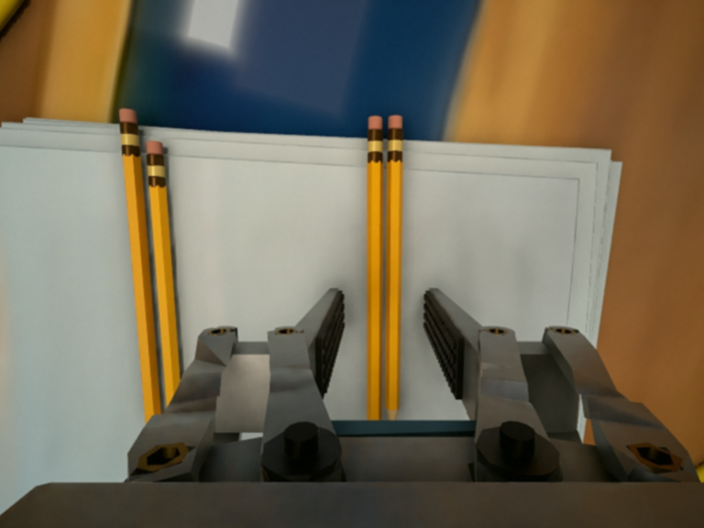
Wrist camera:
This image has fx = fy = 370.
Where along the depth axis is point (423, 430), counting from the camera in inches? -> Maybe 2.5 inches.
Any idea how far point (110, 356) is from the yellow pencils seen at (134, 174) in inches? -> It's about 3.7 inches.
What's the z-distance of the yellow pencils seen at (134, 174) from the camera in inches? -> Its depth is about 6.9 inches.
